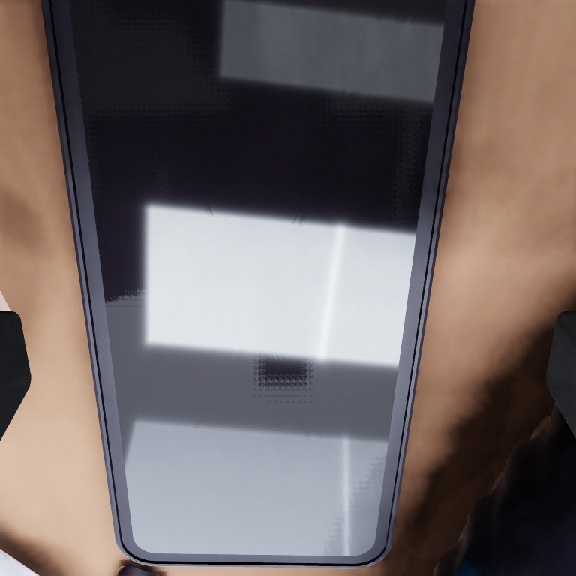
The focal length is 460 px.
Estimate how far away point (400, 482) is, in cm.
11.9
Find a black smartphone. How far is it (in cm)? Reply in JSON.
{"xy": [305, 190], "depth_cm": 9.3}
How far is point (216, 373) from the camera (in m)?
0.108
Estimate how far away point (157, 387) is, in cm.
10.9
